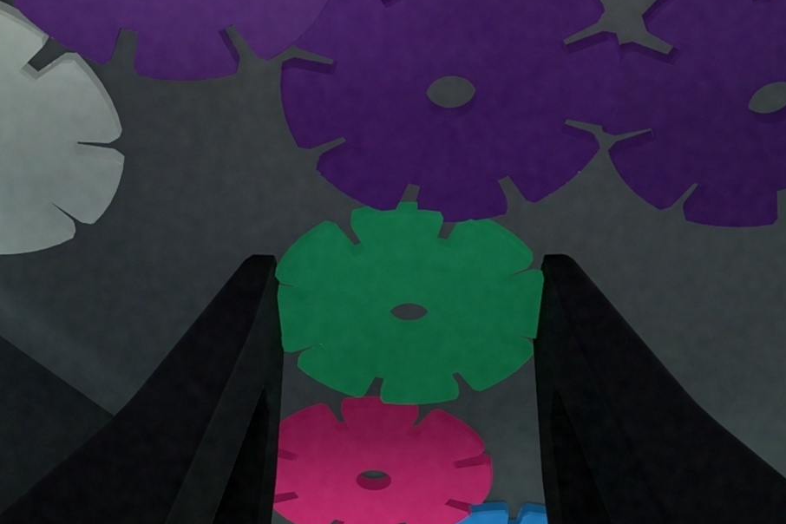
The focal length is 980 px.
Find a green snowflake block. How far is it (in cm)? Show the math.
Pixel: (376, 272)
Opposite edges: (278, 303), (540, 303)
Apparent span = 540 − 278 = 262 px
Physical span ≈ 3.0 cm
Distance = focal length × physical span / apparent span = 980 × 3.0 / 262 = 11.2 cm
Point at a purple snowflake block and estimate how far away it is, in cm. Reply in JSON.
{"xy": [785, 145], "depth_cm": 9.7}
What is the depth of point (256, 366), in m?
0.096
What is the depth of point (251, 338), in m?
0.092
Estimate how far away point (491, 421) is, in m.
0.130
